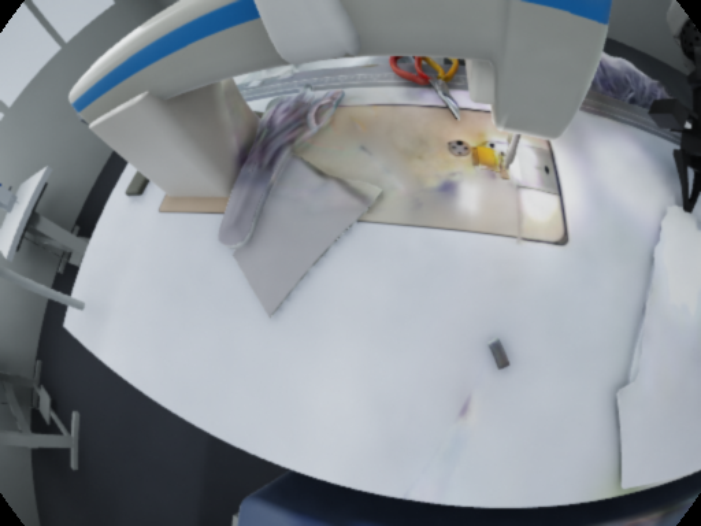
Note to self: check how much farther the point at x=282, y=159 is from the camera than the point at x=300, y=11.
Answer: roughly 204 mm
How much distance lies between the point at x=212, y=158 and the metal plate at x=537, y=158, point to point?
Answer: roughly 358 mm
What distance is the metal plate at x=537, y=158 from the camera at?
Answer: roughly 260 mm
what is distance of the grey cloth at x=300, y=239 to the camera
Answer: roughly 278 mm
